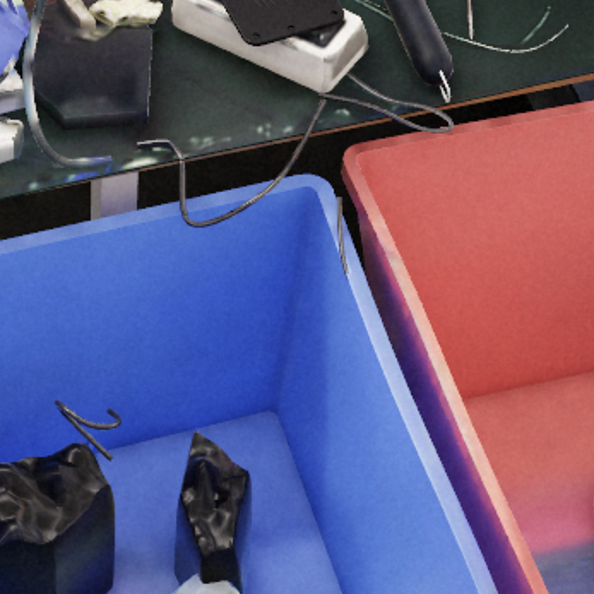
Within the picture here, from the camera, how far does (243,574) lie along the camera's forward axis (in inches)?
127.52

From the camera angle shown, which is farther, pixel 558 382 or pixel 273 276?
pixel 558 382

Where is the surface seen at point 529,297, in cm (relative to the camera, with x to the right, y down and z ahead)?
(23.0, 0.0, 346.3)

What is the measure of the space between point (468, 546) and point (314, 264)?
1.292 feet

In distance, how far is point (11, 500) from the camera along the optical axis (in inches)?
124.11

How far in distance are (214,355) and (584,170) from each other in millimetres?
400

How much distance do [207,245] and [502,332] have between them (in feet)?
1.220

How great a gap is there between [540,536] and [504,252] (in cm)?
27.8

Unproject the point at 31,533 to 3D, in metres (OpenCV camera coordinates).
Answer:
(-0.237, 0.211, 3.142)

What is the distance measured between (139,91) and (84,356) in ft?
0.904

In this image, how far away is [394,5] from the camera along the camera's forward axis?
3.265 metres

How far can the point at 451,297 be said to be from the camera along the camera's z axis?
11.254ft

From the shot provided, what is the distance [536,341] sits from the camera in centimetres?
350.0

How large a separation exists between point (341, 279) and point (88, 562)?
0.348m

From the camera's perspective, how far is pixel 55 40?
322.4cm

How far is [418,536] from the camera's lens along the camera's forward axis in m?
3.088

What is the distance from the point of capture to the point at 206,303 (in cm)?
331.0

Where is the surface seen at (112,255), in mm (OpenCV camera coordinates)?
(-170, -38, 3223)

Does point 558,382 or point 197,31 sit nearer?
point 197,31

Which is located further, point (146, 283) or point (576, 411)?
point (576, 411)

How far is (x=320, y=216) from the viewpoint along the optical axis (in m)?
3.236
